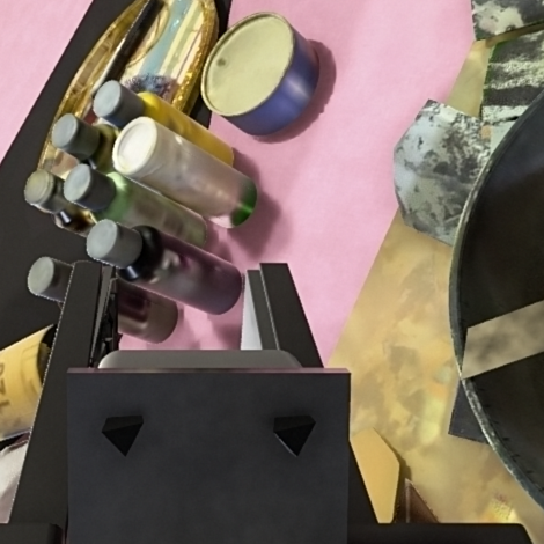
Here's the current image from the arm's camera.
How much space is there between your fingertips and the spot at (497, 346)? 0.157m
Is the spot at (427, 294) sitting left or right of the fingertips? right
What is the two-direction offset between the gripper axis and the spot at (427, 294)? right by 0.121m and down by 0.091m
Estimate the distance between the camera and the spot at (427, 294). 0.357m
